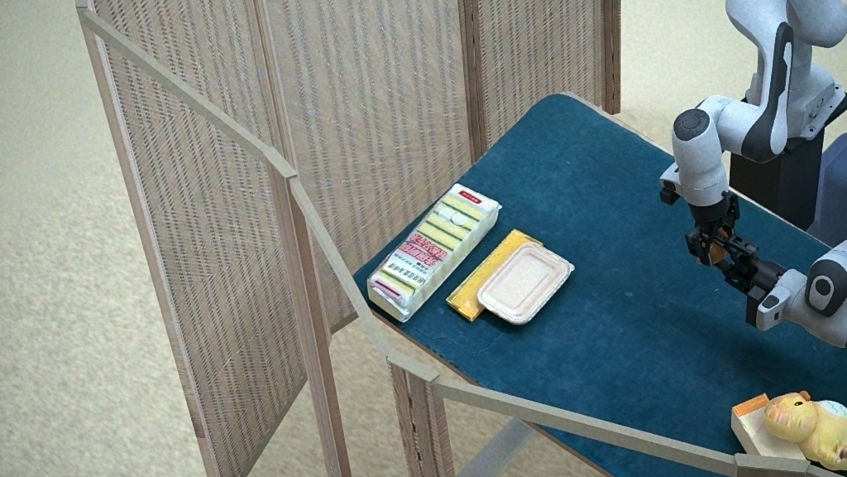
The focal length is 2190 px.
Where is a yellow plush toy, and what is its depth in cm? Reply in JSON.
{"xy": [813, 421], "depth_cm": 407.2}
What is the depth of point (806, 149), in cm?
471.1
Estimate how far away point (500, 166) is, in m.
4.67
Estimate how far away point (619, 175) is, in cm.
462.9
